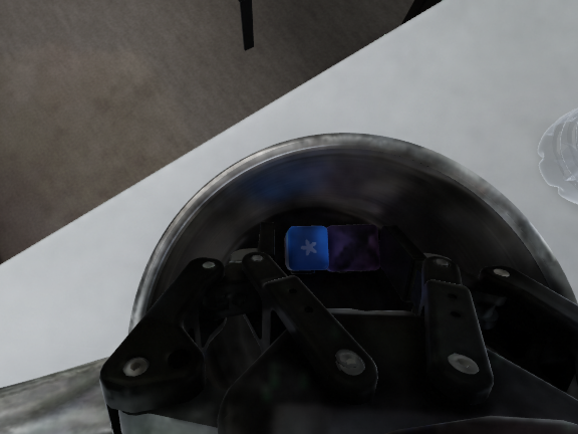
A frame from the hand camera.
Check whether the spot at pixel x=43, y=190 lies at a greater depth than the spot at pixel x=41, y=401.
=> yes
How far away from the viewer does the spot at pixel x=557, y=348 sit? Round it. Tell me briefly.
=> About 4 in.
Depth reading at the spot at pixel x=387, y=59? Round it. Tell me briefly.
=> 9 in or so.
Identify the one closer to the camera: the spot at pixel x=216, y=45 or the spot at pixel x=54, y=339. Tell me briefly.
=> Should be the spot at pixel x=54, y=339.
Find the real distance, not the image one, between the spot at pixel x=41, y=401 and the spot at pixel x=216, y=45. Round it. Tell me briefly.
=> About 45 in, straight-line.
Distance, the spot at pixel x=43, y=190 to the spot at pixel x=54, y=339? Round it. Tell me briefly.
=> They're about 38 in apart.
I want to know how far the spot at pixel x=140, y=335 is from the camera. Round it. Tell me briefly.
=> Looks like 3 in.
